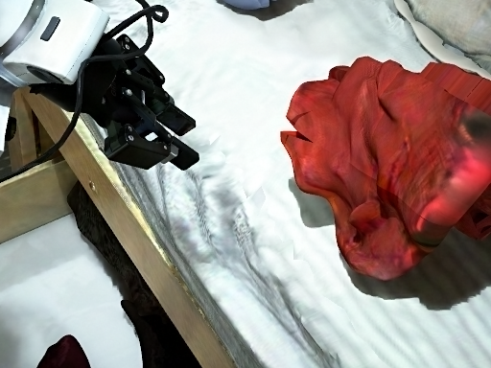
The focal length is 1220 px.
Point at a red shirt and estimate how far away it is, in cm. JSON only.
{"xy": [404, 133], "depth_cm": 114.1}
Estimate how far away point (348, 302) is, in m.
1.25
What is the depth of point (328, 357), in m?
1.23
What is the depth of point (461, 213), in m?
1.11
